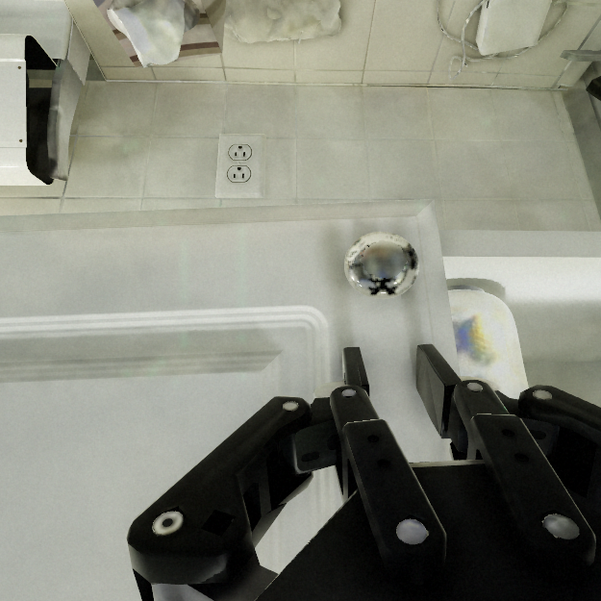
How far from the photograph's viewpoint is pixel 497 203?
0.586 m

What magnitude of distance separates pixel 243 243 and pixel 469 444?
0.455 feet

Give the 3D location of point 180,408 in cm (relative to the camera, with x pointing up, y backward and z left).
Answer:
(-4.7, -17.1, 5.2)

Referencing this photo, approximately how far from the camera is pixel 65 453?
0.167 m

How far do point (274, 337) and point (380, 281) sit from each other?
5.8cm

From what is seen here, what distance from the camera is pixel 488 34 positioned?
55.1cm

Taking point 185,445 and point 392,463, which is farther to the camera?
point 185,445

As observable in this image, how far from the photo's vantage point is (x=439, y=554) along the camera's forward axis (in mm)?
62

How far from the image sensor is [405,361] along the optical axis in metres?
0.172

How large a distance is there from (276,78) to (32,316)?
1.982 feet

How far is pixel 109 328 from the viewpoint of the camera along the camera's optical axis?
0.624ft

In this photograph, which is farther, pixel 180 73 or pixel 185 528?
pixel 180 73

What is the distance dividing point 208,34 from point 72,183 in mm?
294

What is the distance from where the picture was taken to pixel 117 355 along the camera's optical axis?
0.186 m

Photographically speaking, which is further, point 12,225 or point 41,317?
point 12,225

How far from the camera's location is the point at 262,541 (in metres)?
0.151

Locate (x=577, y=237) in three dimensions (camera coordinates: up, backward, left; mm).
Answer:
(39, -234, -171)

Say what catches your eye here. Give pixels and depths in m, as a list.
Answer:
- white power adapter [502,21]: 0.534 m
- crumpled tissue [296,0]: 0.531 m
